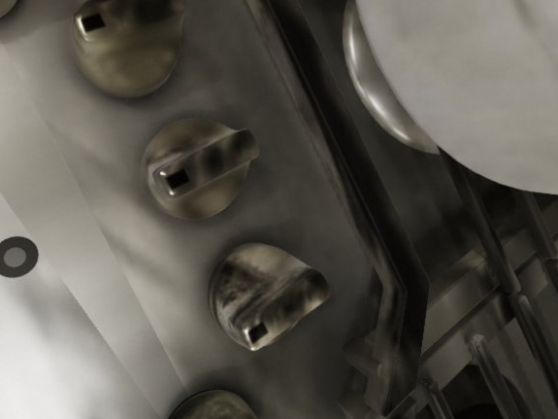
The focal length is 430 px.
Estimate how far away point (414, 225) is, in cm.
27.7
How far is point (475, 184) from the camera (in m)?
0.301
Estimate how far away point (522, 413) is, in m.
0.280
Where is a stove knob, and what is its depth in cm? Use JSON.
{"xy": [176, 171], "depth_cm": 15.7}
